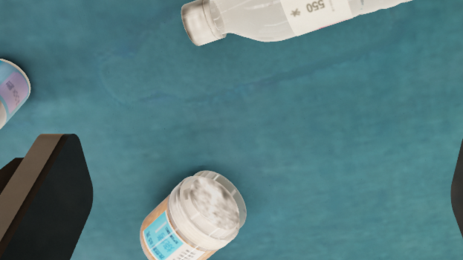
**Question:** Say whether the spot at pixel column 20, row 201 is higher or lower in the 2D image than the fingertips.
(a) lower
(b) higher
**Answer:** a

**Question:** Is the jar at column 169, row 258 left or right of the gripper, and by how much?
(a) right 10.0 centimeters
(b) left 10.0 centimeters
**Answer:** b

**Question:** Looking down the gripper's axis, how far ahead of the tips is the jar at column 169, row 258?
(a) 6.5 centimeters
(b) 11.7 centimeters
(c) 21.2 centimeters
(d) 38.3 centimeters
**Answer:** c

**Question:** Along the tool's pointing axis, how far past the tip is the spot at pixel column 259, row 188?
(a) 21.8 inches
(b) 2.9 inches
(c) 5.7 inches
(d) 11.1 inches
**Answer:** d

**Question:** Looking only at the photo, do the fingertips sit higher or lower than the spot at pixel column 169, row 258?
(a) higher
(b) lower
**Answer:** a

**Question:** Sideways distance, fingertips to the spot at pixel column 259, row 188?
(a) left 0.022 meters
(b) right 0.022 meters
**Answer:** a

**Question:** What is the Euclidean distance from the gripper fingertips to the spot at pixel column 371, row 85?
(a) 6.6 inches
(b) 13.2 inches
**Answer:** b

